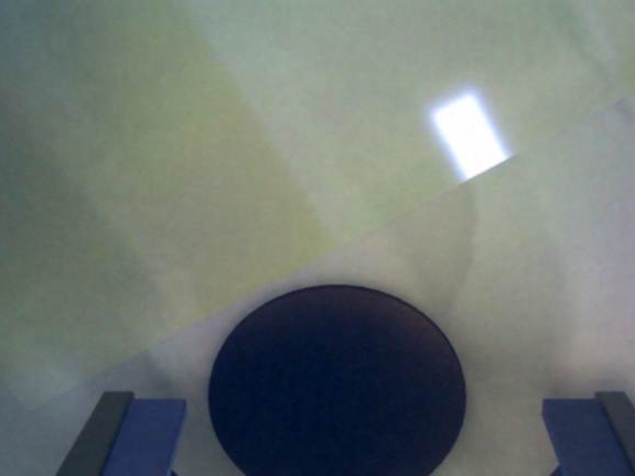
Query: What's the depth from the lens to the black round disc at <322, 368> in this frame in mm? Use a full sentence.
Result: The distance from the camera to the black round disc at <322, 368> is 142 millimetres.
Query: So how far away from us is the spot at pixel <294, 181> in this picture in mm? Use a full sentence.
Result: Looking through the camera, the spot at pixel <294, 181> is about 132 millimetres away.
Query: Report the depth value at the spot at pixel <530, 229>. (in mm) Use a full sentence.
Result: The estimated depth of the spot at pixel <530, 229> from the camera is 134 millimetres.
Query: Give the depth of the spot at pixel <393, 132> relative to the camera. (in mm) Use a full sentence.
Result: The estimated depth of the spot at pixel <393, 132> from the camera is 129 millimetres.
